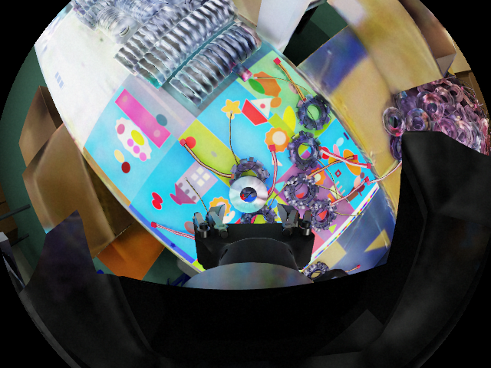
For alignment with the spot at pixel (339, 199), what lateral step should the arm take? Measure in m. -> 0.168 m to the right
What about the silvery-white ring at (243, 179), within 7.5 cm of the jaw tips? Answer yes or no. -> yes
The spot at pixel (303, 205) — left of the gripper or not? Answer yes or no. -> no
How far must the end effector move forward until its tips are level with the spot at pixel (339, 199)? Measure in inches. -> 2.1 in
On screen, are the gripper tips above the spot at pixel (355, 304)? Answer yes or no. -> yes
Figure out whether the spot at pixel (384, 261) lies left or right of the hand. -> right
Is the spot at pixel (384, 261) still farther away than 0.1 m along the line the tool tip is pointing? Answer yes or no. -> no
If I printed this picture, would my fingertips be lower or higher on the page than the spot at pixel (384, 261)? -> higher
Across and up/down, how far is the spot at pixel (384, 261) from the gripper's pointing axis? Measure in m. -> 0.366 m to the right, then 0.191 m down
